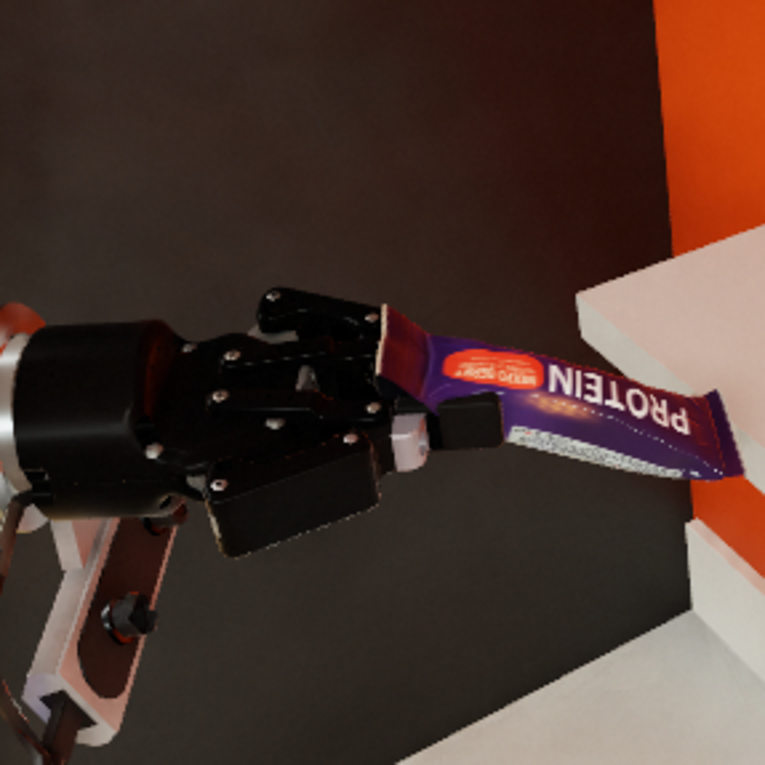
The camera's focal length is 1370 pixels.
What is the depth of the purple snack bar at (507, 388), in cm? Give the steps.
Actual size ≈ 14.0 cm
Edges: (375, 355), (740, 448)
Size in the image = √((740 - 375)² + (448 - 355)²) = 377 px
Distance = focal length × actual size / size in the image = 1370 × 14.0 / 377 = 50.9 cm
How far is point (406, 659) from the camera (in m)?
1.043
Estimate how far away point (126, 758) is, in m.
0.961
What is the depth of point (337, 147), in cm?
80.9
